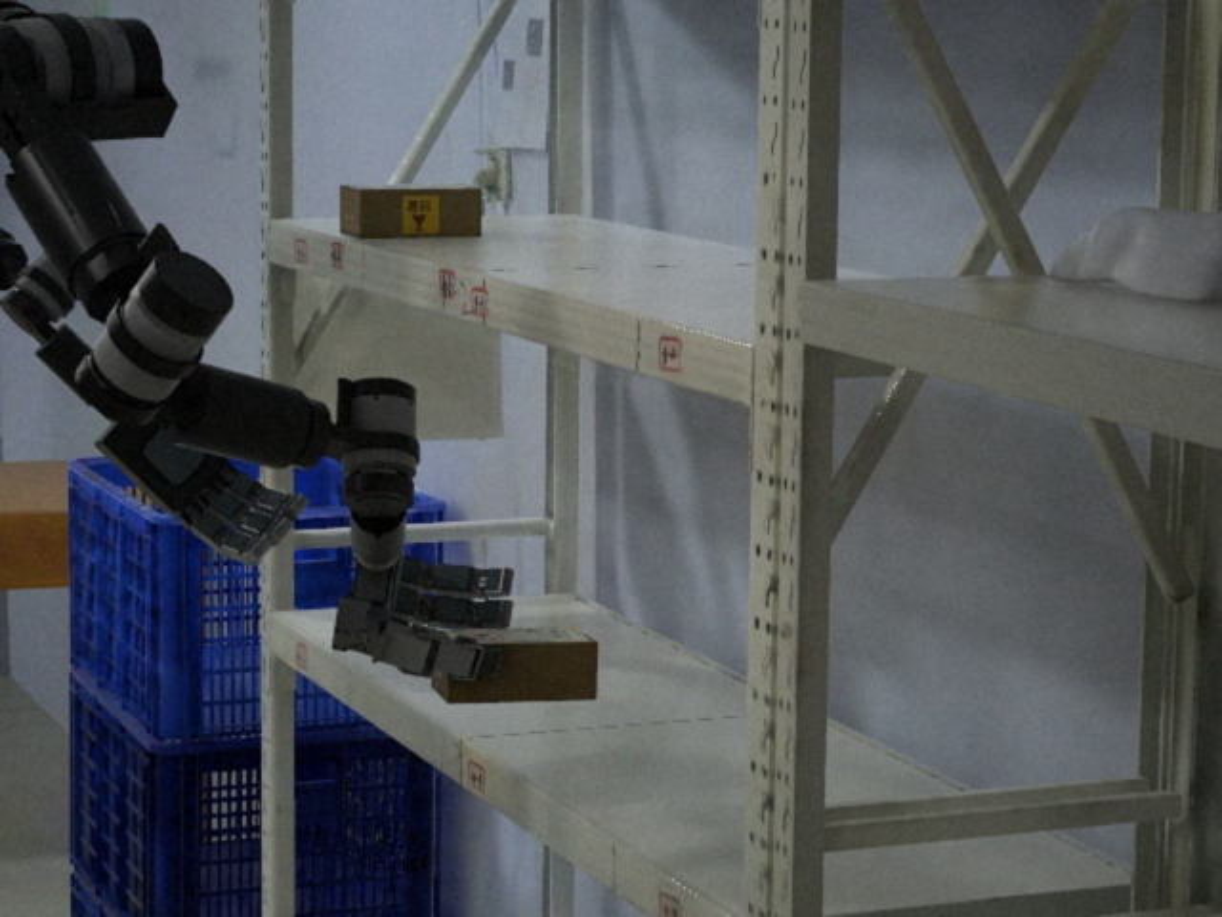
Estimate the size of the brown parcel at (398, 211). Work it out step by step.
Physical span ≈ 16.0 cm
Edges: (339, 211), (480, 211)
Span in the image = 480 − 339 = 141 px
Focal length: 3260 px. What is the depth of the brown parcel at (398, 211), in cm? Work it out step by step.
Depth = focal length × physical span / span in the image = 3260 × 16.0 / 141 = 369.9 cm
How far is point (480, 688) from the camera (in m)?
3.058
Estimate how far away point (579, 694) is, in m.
3.083
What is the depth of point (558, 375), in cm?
408.9
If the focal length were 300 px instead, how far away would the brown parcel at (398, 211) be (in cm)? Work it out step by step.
Depth = focal length × physical span / span in the image = 300 × 16.0 / 141 = 34.0 cm
